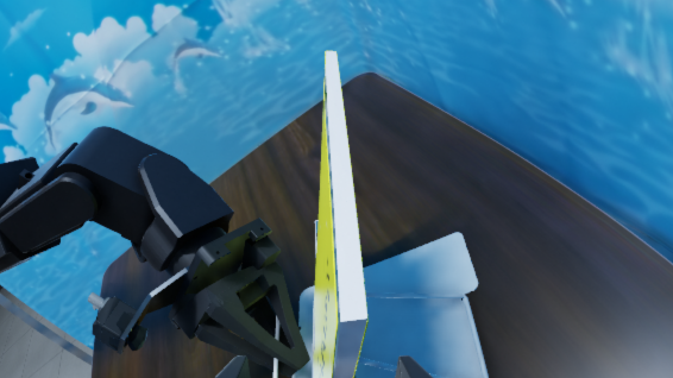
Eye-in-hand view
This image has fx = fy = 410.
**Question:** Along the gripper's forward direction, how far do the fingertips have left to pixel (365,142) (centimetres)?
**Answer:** 42.3 centimetres

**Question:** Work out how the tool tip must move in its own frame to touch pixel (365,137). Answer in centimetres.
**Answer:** right 6.0 centimetres, down 3.8 centimetres, forward 43.3 centimetres

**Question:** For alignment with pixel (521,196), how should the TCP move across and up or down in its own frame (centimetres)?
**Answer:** right 17.6 centimetres, down 3.9 centimetres

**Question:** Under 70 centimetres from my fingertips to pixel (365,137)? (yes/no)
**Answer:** yes

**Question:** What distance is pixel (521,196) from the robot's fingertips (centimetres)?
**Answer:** 29.0 centimetres

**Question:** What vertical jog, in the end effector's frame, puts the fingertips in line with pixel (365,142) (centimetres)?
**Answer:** down 4.2 centimetres

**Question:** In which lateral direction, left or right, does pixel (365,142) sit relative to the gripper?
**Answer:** right

